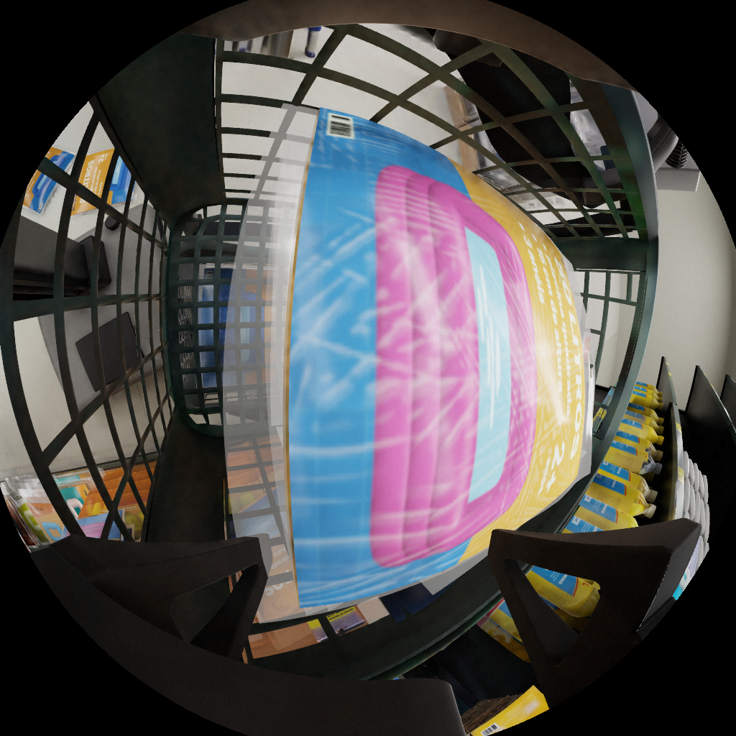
Tell me how far into the scene the pool pack @ [468, 343] sits, measured from the camera. Answer in a sentence.

The range from the camera to the pool pack @ [468, 343] is 3.9 in.

Tell me how far into the scene the green shopping trolley @ [525, 129] sits, measured from the camera. Answer in a sentence.

The range from the camera to the green shopping trolley @ [525, 129] is 3.8 in.

Tell me how far into the scene pixel [323, 140] sits, measured from the camera. Answer in a sentence.

The range from the camera to pixel [323, 140] is 3.4 in.

Tell me how far into the scene pixel [541, 305] sits, measured from the camera. Answer in a sentence.

The range from the camera to pixel [541, 305] is 5.3 in.

Tell me how far into the scene pixel [469, 466] sits, measured from the camera. Answer in a sentence.

The range from the camera to pixel [469, 466] is 3.8 in.

Tell me how far into the scene pixel [133, 235] sits, measured from the camera. Answer in a sentence.

The range from the camera to pixel [133, 235] is 17.3 in.

